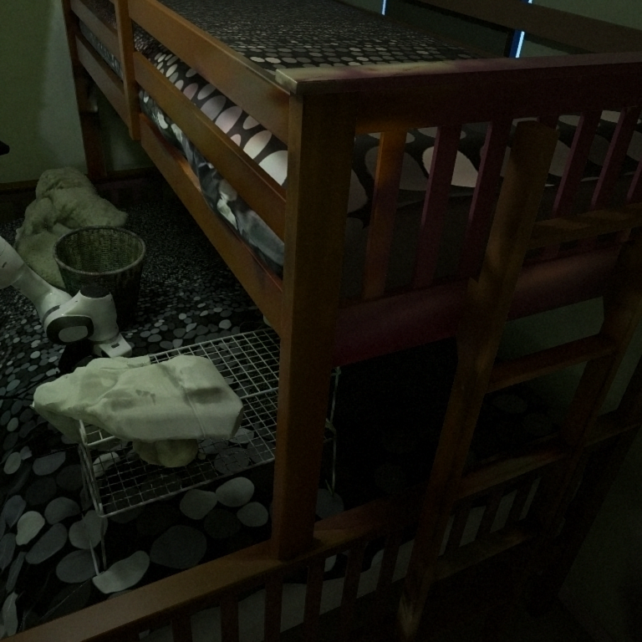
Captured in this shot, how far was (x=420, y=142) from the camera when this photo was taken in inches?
42.09

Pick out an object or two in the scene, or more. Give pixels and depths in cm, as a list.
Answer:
- white wire rack (81,449): 142.2 cm
- wicker basket (125,277): 192.4 cm

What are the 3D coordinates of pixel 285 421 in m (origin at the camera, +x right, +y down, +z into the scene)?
(-0.058, 0.165, 1.023)

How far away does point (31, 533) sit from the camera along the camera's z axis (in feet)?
4.70

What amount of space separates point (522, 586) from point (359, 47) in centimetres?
156.0

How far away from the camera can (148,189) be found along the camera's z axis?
300.6 centimetres

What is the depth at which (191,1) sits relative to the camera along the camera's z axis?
2.16 metres

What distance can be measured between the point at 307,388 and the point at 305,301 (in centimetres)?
16.9

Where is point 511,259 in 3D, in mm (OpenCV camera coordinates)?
(287, -93, 942)

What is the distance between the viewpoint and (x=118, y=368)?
1323 mm

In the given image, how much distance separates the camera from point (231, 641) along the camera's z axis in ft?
4.41

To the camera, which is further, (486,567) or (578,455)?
(486,567)

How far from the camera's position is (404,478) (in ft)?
5.41

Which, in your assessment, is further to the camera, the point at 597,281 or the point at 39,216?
the point at 39,216

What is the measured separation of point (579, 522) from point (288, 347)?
1.34 metres

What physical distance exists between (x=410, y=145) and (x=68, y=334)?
3.190 feet

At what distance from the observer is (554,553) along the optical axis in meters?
1.92
